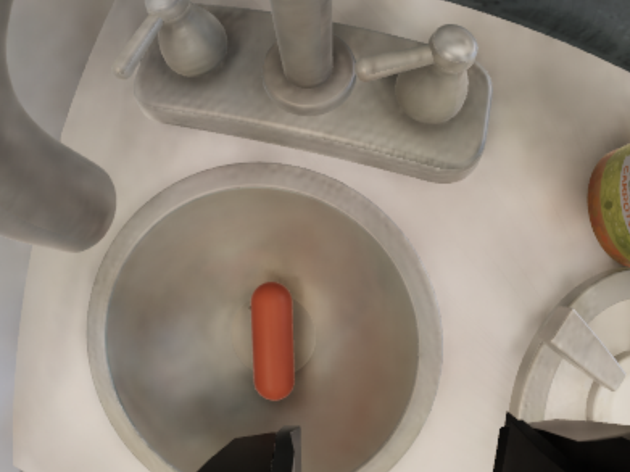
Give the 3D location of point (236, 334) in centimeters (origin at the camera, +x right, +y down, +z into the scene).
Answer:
(-4.5, 5.5, 23.3)

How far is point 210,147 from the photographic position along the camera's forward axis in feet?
0.599

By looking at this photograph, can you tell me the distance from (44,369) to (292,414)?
0.444 ft

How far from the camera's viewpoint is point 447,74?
132 millimetres

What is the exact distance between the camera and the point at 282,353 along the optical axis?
20.9 cm

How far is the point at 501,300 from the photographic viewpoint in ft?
0.565

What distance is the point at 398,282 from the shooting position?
0.585ft

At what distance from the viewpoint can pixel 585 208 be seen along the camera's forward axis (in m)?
0.174

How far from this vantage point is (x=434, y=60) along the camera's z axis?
0.125 metres

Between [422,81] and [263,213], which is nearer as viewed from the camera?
[422,81]

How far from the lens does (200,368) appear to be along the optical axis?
0.223m

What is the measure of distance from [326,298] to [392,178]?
0.267 feet

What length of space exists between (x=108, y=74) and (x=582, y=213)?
24.1 cm

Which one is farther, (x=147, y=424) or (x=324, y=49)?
(x=147, y=424)

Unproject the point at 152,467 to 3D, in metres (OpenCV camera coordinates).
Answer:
(-0.078, 0.109, 0.171)

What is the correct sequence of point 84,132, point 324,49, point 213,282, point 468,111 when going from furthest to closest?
point 213,282, point 84,132, point 468,111, point 324,49

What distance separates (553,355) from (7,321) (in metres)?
0.258
